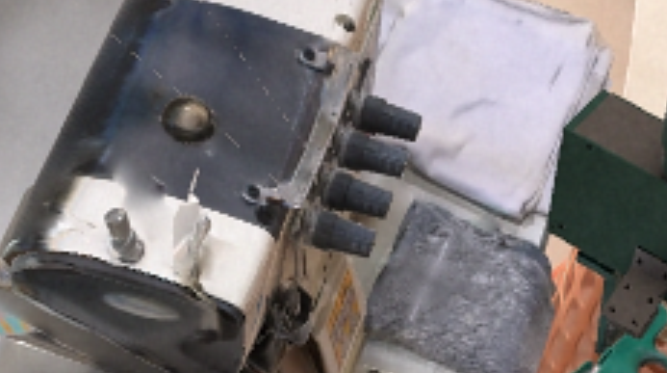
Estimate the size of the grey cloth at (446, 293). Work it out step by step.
Real span ≈ 12.1 cm
Opposite edges: (384, 265), (548, 339)
Span in pixels = √((548 − 384)² + (339 − 265)²) = 180 px
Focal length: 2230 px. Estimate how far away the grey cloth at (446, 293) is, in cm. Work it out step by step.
Depth = focal length × real span / span in pixels = 2230 × 12.1 / 180 = 149.9 cm
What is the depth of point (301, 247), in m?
1.286
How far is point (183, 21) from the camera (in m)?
1.273
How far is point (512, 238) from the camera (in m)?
1.514
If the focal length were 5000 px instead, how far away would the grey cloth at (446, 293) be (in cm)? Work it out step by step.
Depth = focal length × real span / span in pixels = 5000 × 12.1 / 180 = 336.1 cm
